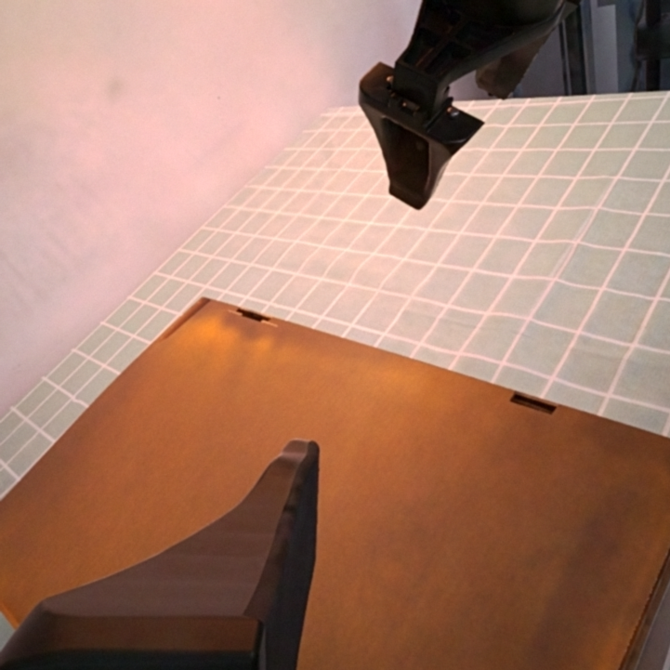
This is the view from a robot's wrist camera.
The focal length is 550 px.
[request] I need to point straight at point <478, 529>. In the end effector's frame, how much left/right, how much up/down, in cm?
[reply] right: 0.6 cm; down: 6.4 cm
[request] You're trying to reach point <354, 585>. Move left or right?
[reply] left
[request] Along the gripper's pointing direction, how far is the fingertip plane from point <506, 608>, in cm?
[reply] roughly 4.5 cm
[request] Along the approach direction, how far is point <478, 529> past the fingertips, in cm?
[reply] roughly 7.2 cm
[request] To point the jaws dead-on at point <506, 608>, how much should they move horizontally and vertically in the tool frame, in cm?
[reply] right: 1.0 cm; down: 7.6 cm
